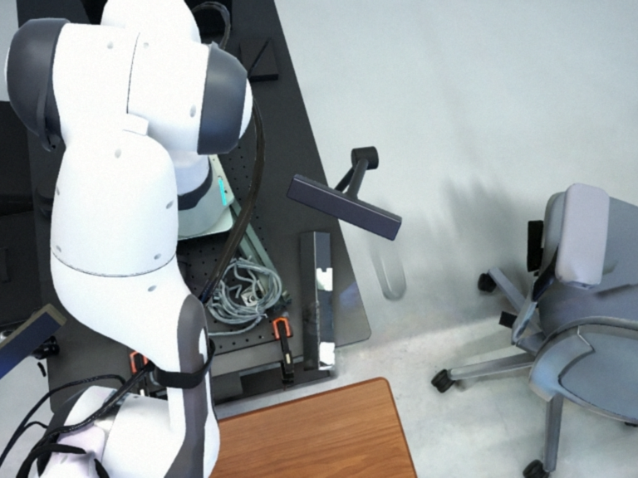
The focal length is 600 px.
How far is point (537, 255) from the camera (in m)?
1.58
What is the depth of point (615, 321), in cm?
110.0
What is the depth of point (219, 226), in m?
1.20
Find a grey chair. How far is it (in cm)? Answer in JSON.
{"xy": [613, 302], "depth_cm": 151.5}
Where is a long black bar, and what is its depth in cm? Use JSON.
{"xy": [320, 345], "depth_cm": 116.7}
